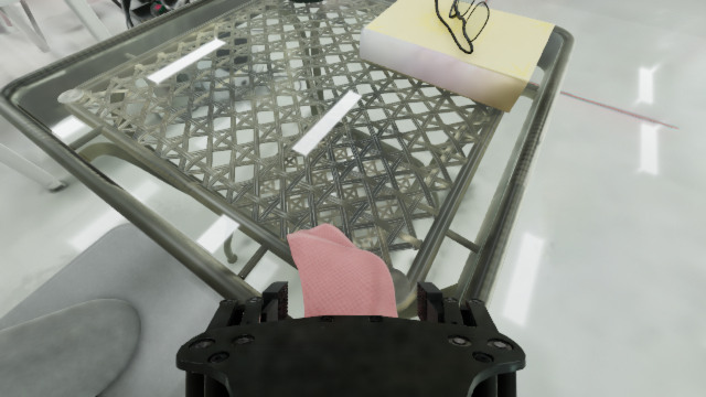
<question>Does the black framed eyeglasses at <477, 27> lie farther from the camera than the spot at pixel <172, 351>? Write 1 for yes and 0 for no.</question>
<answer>0</answer>
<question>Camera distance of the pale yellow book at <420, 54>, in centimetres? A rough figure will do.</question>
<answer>Around 33 cm.</answer>
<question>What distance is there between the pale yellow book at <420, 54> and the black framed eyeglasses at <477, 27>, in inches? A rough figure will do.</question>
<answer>They're about 3 in apart.</answer>
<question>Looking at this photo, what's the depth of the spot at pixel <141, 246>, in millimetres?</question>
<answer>It's about 629 mm away.</answer>
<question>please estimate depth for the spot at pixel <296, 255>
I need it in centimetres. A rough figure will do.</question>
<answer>The spot at pixel <296, 255> sits about 18 cm away.</answer>
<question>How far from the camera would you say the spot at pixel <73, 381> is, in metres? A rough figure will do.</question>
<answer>Maybe 0.42 m.</answer>
